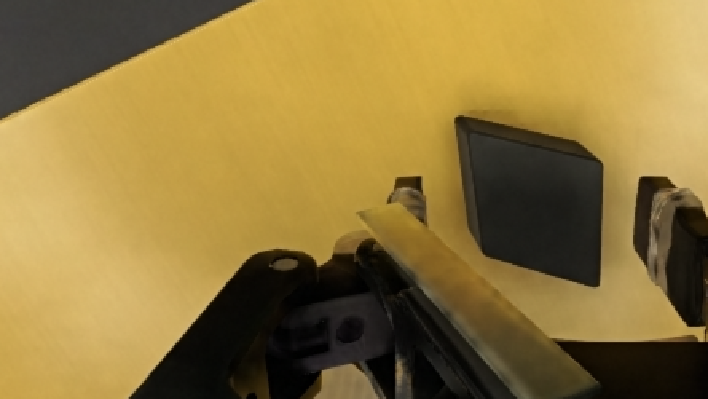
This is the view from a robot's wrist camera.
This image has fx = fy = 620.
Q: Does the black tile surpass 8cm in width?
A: No.
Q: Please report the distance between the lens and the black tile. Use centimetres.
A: 20.5cm.
